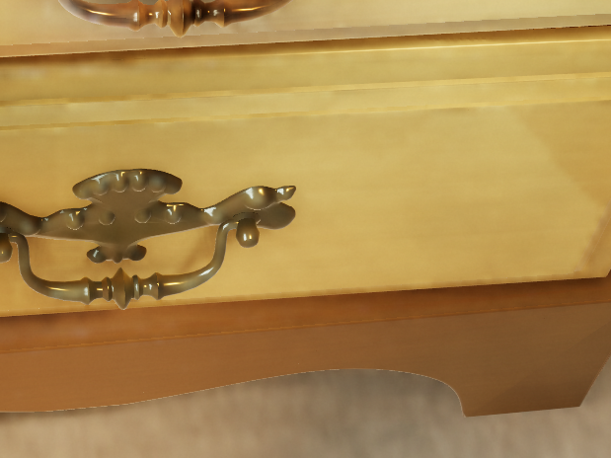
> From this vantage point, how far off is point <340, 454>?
0.911 meters
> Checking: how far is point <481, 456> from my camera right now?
0.919 meters
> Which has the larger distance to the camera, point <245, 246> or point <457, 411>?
point <457, 411>
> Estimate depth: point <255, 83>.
0.700 meters
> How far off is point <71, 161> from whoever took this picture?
0.710 meters
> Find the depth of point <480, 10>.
0.667 meters
